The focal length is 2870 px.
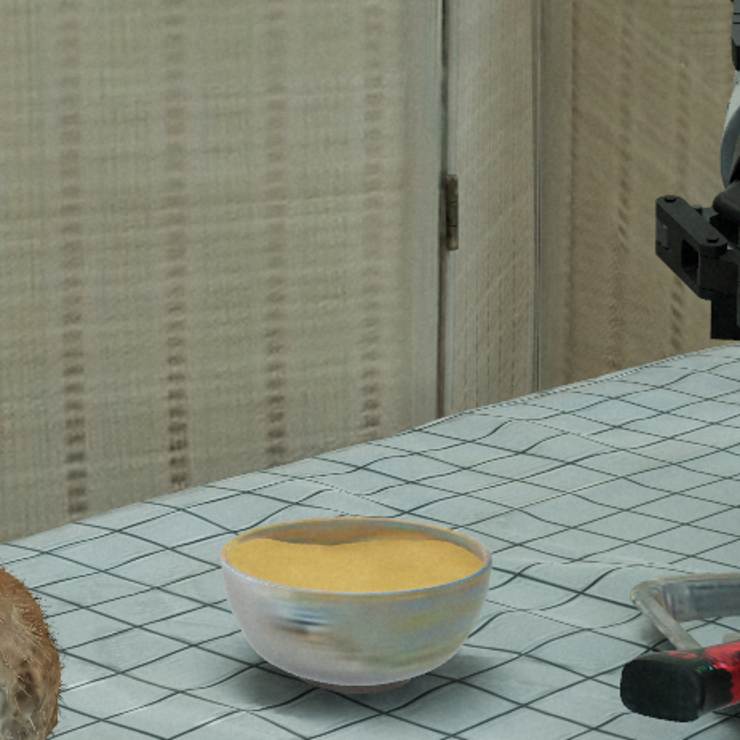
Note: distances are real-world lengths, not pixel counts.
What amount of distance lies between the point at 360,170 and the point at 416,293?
87mm

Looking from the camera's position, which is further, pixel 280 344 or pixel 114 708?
pixel 280 344

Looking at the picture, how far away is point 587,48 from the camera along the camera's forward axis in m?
2.214

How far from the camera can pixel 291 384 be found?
1689mm

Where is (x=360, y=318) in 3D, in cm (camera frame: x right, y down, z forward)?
(-0.6, -3.0, 170.4)

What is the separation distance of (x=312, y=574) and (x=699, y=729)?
0.593ft

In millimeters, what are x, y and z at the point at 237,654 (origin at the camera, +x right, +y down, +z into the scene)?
(-58, 125, 1259)

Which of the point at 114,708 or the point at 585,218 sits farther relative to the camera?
the point at 585,218

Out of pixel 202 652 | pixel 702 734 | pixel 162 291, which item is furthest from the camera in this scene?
pixel 162 291

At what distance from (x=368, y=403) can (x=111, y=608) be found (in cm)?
42.5

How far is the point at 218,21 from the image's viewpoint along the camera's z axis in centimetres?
162.1

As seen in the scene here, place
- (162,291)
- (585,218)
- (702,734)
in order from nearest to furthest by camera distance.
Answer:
(702,734) < (162,291) < (585,218)

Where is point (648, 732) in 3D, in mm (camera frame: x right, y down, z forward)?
(114, 149, 1177)

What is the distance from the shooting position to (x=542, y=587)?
1.367 m

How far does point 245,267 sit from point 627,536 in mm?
318

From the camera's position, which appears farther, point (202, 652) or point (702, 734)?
point (202, 652)

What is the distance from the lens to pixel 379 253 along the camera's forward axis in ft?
5.585

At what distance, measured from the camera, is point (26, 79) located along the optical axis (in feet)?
5.149

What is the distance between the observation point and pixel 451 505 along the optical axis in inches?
58.88

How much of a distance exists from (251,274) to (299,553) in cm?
43.2

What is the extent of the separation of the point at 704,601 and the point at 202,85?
476 millimetres

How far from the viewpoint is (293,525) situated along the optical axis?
1273 millimetres

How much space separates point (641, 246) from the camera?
89.32 inches
